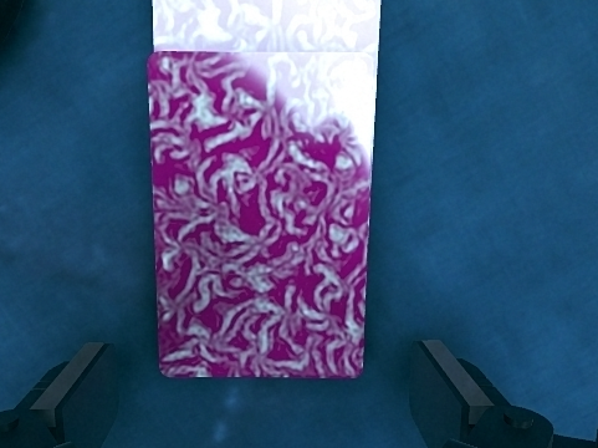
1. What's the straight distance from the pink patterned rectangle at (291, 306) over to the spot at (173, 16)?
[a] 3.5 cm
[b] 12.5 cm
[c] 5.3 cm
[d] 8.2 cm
[d]
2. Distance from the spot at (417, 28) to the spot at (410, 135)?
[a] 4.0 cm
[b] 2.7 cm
[b]
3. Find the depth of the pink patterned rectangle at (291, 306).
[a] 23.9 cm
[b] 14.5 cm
[b]
